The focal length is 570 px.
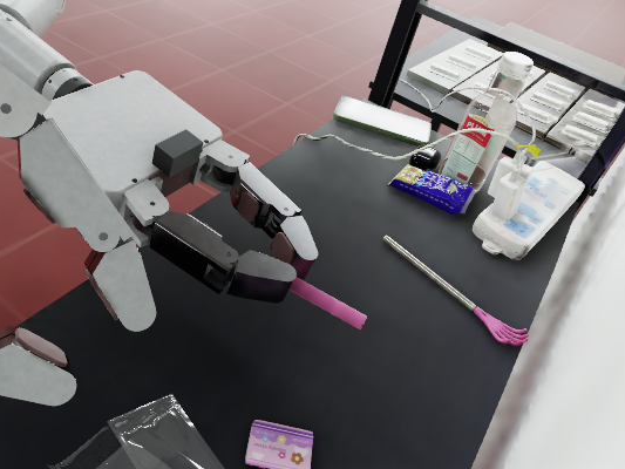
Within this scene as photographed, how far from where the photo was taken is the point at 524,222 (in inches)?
30.43

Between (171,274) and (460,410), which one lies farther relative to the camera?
(171,274)

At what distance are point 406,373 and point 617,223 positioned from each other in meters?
0.454

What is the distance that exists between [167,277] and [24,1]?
1.390 ft

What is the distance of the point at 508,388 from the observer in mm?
859

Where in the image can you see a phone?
[387, 124]

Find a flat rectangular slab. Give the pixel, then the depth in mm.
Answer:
(441, 77), 1125 mm

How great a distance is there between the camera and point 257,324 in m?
0.580

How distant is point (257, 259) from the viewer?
488 mm

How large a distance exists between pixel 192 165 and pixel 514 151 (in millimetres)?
648

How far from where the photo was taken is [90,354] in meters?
0.510

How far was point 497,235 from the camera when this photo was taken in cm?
75.2

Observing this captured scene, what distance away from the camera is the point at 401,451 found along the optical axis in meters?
0.510

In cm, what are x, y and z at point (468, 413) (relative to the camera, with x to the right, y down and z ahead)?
(15.2, 17.5, 55.8)

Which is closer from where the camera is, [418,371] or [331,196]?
[418,371]

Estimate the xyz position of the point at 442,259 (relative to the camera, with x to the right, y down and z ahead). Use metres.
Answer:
(0.165, 0.032, 0.726)

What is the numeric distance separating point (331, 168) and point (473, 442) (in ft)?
1.406

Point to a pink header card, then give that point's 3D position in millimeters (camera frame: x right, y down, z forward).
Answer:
[282,447], at (-26, 182, 483)

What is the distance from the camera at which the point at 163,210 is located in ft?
1.593

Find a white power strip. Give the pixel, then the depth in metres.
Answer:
[524,226], 0.764 metres

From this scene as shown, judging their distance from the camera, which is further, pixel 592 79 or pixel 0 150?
pixel 0 150

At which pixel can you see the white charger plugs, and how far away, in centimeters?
[502,203], 75.0 centimeters

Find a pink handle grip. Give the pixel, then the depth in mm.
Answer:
[299, 285], 512 mm
